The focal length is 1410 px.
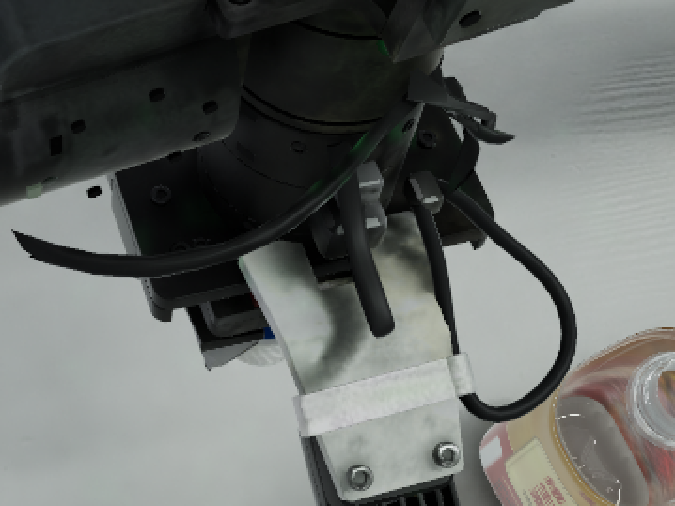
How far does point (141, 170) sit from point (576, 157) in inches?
12.69

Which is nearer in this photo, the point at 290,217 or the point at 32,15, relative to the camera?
the point at 32,15

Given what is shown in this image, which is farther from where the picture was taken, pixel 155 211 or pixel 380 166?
pixel 155 211

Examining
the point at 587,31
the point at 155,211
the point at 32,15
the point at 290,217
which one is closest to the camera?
the point at 32,15

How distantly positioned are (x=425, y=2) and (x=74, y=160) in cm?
8.3

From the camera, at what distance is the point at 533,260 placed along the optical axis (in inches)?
15.94

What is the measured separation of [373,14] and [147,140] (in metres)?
0.06

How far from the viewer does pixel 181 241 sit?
15.25 inches

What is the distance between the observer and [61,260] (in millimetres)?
290

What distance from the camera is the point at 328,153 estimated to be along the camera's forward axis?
35.2 cm

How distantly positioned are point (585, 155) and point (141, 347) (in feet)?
0.74

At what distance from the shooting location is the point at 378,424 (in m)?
0.38

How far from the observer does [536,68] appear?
0.69 meters

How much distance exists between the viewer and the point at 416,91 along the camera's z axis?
0.34 metres

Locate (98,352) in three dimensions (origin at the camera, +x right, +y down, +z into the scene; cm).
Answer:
(-10.8, 4.5, 63.1)

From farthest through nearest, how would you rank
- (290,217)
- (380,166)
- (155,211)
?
(155,211) > (380,166) > (290,217)

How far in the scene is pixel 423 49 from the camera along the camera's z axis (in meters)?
0.29

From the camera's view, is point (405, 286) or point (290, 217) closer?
point (290, 217)

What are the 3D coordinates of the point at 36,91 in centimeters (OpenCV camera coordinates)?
(-6.1, -3.3, 28.5)

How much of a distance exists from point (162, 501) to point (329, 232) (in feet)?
0.93

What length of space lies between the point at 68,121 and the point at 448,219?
0.14 meters

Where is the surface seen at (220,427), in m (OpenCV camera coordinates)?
(-0.052, 0.078, 0.624)

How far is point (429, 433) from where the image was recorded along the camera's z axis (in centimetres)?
37.9
